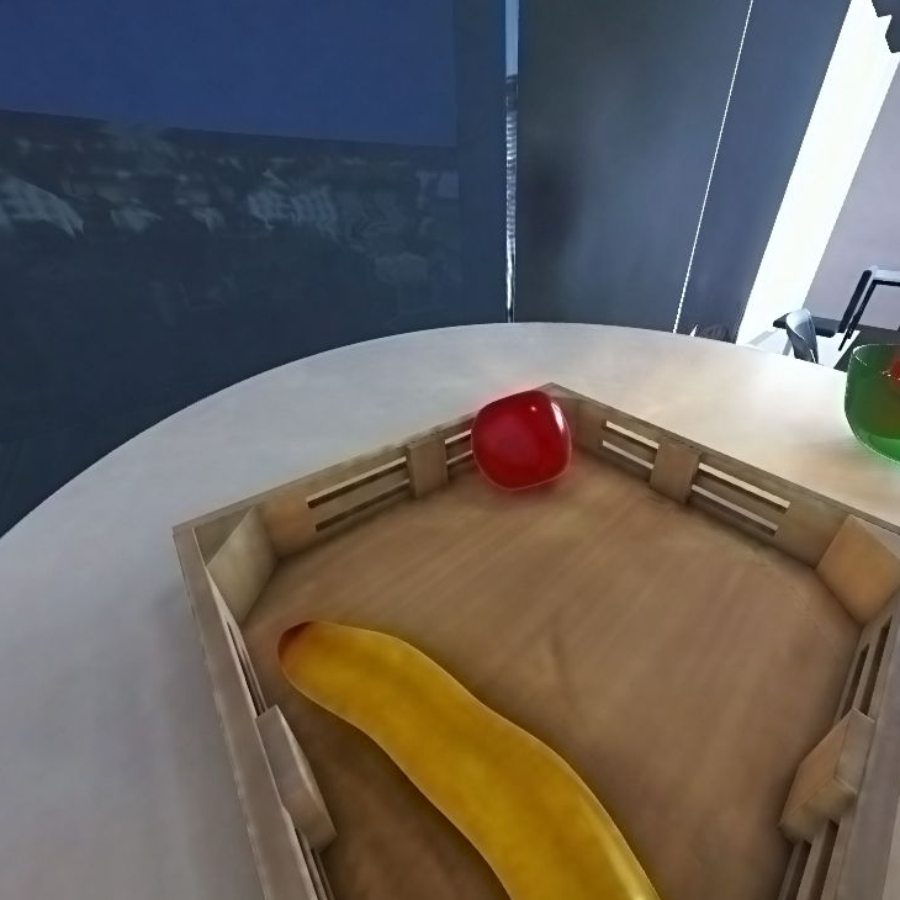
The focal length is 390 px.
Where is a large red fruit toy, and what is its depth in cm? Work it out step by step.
Pixel: (529, 458)
Opposite edges: (473, 456), (568, 425)
Apparent span = sqrt((568 - 473)**2 + (456 - 425)**2) = 100 px
True span ~ 7.5 cm
Distance from the camera = focal length * true span / apparent span = 390 * 7.5 / 100 = 29.2 cm
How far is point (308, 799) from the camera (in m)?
0.123
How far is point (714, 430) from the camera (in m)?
0.419
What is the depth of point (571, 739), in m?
0.171
